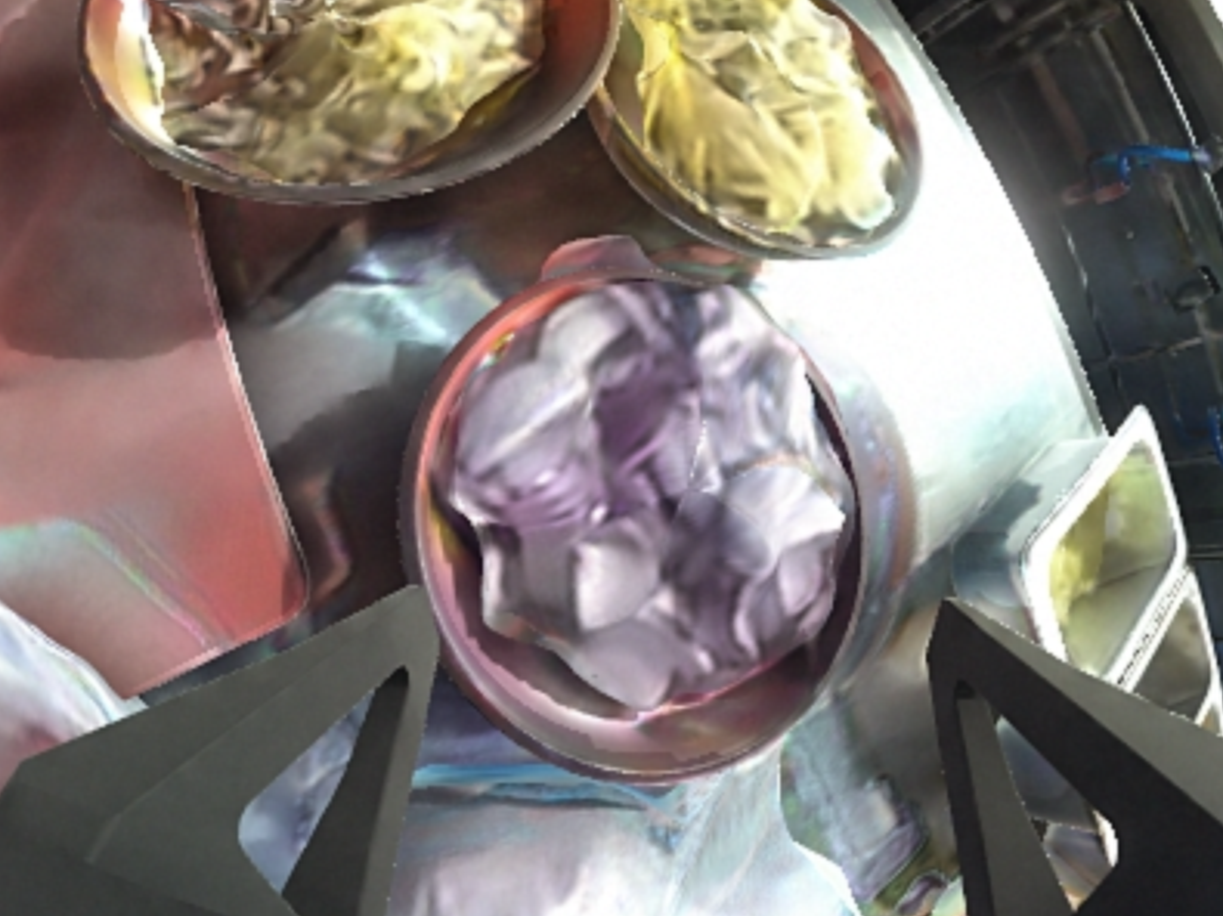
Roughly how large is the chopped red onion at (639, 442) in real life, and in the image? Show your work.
Physical size ~ 14.0 cm
Endpoints: (596, 291), (712, 692)
Size in the image = sqrt((712 - 596)**2 + (692 - 291)**2) = 417 px
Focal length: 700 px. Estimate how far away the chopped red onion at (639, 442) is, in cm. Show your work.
Depth = focal length * physical size / size in the image = 700 * 14.0 / 417 = 23.5 cm
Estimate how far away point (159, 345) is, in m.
0.160
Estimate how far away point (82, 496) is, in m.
0.146
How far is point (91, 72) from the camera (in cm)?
11.2
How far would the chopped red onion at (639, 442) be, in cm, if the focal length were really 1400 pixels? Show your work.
Depth = focal length * physical size / size in the image = 1400 * 14.0 / 417 = 47.0 cm
